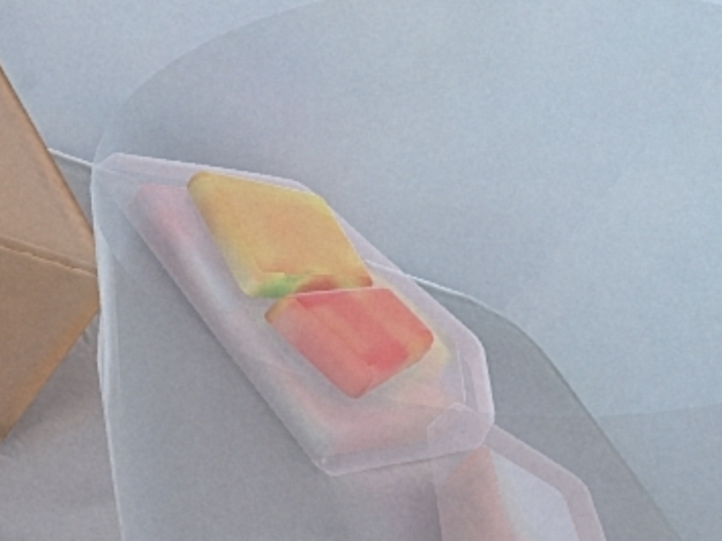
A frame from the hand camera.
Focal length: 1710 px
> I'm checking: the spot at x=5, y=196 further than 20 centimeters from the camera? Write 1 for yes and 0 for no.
1
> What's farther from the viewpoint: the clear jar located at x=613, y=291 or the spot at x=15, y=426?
The spot at x=15, y=426
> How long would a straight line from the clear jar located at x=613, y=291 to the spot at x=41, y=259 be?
17.5 centimeters
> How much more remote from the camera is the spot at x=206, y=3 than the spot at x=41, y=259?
19.2 centimeters
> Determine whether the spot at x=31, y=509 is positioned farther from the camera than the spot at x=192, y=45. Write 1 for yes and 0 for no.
0
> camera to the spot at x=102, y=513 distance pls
40.9 centimeters
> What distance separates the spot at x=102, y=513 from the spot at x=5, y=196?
8.3 centimeters
